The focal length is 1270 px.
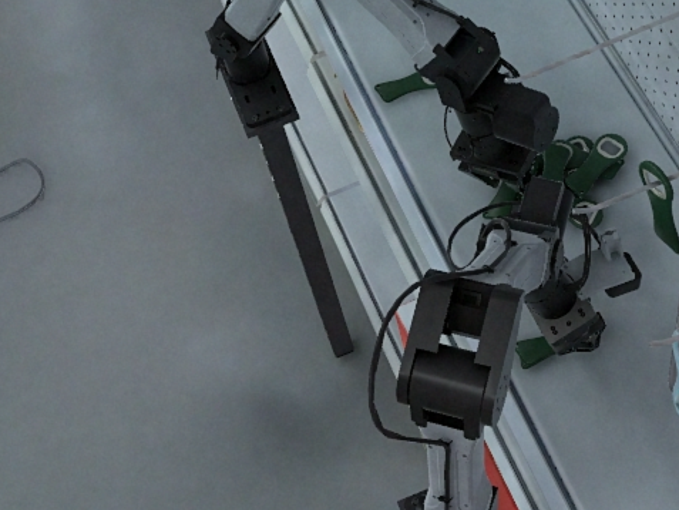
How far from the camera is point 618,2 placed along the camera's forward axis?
1723 mm

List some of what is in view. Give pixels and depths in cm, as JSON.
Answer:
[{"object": "green bottle opener", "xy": [387, 87], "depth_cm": 181.4}]

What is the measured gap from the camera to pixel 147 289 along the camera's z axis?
277.7 cm

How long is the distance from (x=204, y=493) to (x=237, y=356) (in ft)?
0.99

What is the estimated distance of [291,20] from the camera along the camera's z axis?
2330 mm

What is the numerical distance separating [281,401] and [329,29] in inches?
37.32

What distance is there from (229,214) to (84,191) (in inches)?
14.09

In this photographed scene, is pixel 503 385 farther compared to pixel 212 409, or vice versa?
pixel 212 409

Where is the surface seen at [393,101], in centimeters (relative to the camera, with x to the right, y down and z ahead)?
(7.7, -21.8, 180.9)

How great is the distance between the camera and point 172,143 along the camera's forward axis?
297.1 cm

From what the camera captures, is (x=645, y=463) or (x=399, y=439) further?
(x=645, y=463)

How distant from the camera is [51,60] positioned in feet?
10.36

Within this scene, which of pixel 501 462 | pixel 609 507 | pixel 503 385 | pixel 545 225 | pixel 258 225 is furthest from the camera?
pixel 258 225

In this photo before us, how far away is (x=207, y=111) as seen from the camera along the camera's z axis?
3.00m

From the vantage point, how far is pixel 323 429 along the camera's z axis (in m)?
2.55

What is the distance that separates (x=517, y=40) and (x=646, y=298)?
45.4cm

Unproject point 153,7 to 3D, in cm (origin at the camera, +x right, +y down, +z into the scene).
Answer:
(-46.7, -61.8, 319.8)

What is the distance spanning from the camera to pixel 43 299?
2.80 m
